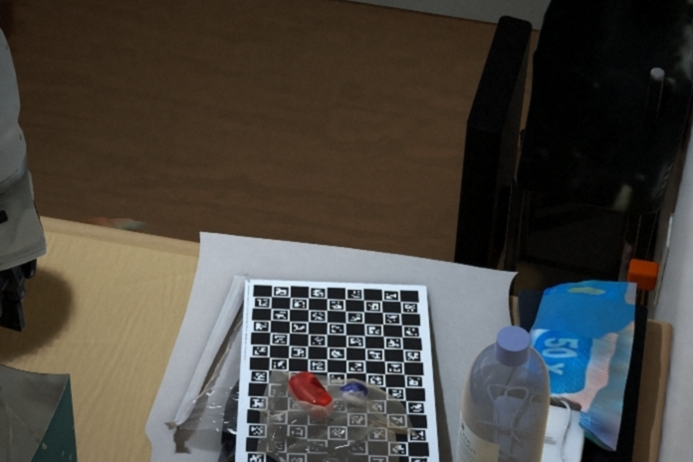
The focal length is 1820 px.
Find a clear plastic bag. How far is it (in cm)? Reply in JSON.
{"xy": [364, 429], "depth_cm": 176.5}
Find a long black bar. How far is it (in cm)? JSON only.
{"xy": [489, 163], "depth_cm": 285.7}
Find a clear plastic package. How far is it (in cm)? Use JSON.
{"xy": [197, 414], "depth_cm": 182.7}
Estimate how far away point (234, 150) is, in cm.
326.5
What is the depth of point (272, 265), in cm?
201.3
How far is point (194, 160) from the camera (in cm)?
324.4
